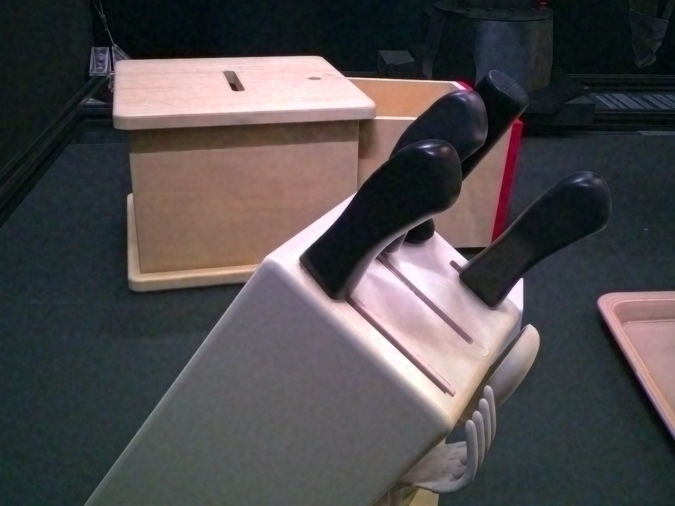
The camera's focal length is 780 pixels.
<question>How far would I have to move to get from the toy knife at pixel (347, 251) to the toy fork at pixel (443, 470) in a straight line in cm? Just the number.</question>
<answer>6.9</answer>
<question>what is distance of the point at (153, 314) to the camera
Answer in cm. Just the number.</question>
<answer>45.0</answer>
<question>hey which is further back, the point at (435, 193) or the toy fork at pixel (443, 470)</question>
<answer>toy fork at pixel (443, 470)</answer>
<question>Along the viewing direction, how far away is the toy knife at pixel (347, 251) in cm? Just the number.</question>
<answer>19.4</answer>
